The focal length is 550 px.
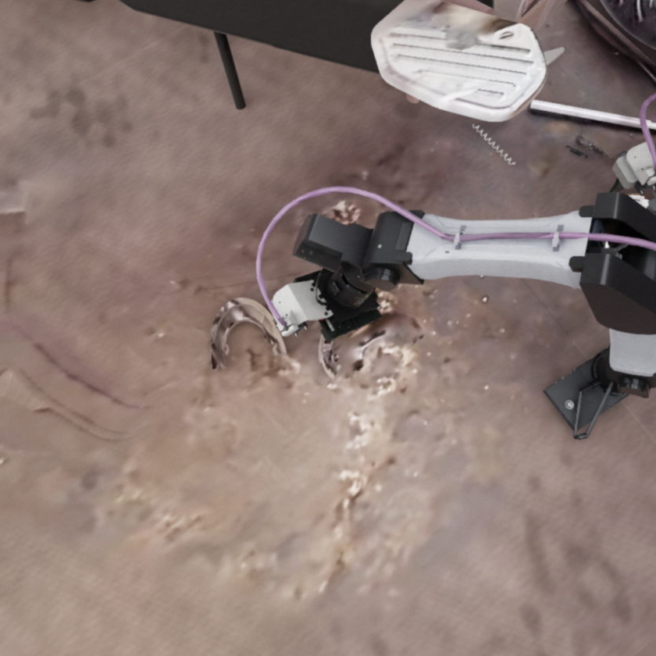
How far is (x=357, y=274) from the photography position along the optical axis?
703 millimetres

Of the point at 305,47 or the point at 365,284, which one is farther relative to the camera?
the point at 305,47

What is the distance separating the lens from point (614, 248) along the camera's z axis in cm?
49.3

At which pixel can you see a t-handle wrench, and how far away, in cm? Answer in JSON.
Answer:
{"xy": [634, 123], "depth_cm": 97.5}

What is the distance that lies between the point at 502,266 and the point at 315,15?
1.414ft

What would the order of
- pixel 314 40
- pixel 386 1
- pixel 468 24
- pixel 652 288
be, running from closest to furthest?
pixel 652 288, pixel 468 24, pixel 386 1, pixel 314 40

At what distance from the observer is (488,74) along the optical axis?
0.523m

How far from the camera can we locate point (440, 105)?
526mm

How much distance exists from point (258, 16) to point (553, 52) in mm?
585

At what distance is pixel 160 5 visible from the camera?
2.578 feet

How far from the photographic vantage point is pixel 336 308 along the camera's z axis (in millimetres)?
766

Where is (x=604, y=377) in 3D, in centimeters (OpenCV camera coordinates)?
(41.0, 7.2, 84.2)

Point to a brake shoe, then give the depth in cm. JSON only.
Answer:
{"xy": [238, 305], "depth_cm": 90.3}

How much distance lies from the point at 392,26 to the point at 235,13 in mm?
318

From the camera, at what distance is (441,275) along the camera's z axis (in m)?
0.614

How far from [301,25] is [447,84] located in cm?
31.9

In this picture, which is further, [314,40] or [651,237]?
[314,40]

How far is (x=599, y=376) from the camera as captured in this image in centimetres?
85.4

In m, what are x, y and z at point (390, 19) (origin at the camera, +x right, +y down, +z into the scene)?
(0.063, -0.317, 0.551)
